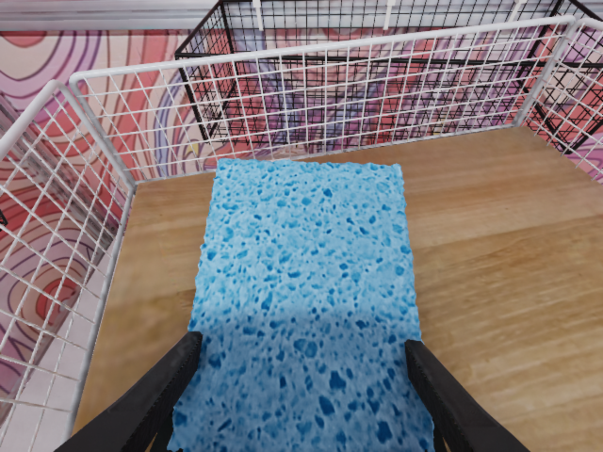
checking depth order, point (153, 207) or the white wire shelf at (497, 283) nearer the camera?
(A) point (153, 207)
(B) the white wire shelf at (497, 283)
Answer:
B
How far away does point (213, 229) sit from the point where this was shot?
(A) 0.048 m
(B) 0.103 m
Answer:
B
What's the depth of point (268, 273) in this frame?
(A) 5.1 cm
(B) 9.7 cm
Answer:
B
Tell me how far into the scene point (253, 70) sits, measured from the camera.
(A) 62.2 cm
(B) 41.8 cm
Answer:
B
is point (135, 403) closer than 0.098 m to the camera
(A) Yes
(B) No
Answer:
A
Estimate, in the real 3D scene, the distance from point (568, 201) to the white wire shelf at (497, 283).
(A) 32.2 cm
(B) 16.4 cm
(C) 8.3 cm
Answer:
C
